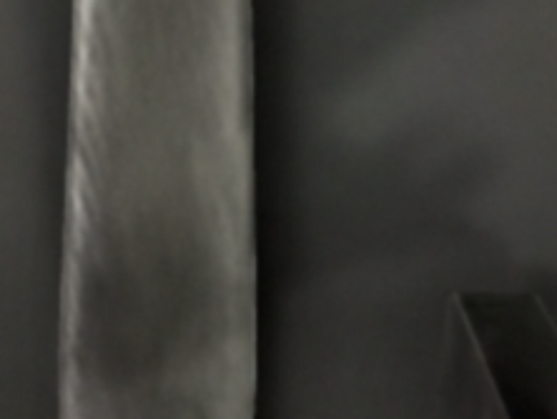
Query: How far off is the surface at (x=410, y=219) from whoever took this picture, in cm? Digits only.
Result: 13.4
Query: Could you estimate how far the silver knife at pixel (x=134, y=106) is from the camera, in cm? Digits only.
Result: 12.1
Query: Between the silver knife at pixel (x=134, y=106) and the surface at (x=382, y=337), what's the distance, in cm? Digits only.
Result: 3.5
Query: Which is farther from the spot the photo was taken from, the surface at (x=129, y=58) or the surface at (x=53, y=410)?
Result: surface at (x=53, y=410)
